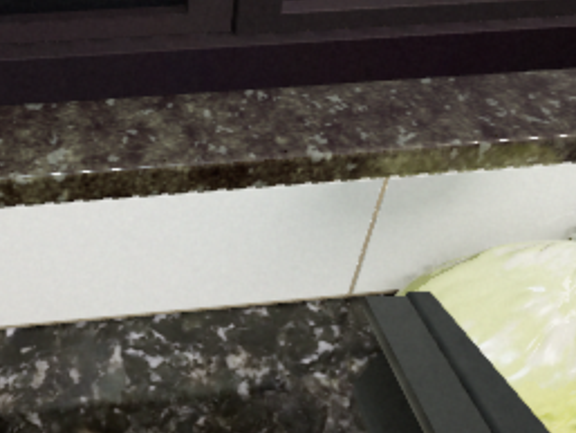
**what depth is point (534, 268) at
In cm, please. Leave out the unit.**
42.6

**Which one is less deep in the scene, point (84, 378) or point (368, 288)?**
point (84, 378)

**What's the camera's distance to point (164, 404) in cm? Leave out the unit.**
40.7

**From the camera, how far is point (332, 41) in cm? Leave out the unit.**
38.5

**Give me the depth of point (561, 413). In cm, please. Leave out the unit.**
41.3

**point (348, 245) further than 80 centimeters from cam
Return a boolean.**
False

